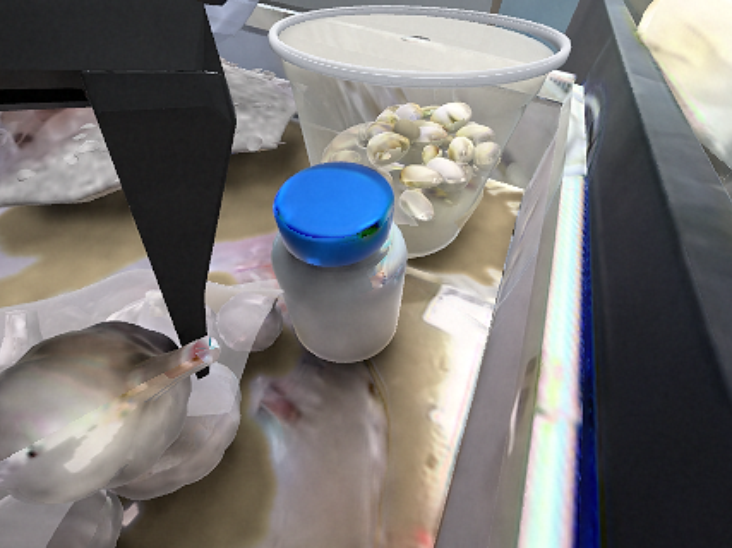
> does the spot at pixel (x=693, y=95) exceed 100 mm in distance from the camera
yes
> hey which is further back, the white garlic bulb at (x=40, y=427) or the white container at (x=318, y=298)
white container
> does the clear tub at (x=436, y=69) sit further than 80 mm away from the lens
yes
